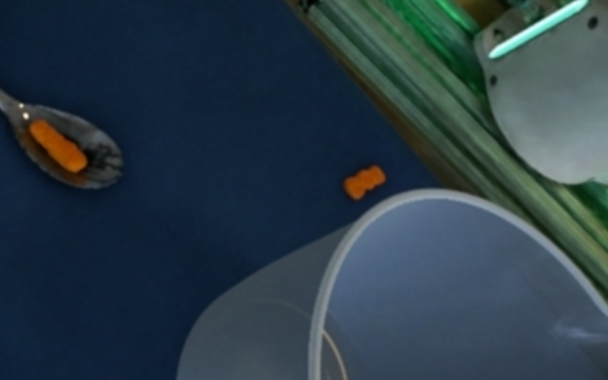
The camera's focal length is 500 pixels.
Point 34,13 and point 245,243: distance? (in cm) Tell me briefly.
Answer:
roughly 16.0 centimeters
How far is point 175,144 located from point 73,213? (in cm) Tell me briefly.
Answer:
~6.6 centimeters
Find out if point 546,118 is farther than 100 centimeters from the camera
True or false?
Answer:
false
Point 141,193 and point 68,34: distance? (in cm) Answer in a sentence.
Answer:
That's roughly 9.1 centimeters.
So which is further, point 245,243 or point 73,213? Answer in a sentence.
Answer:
It would be point 245,243.
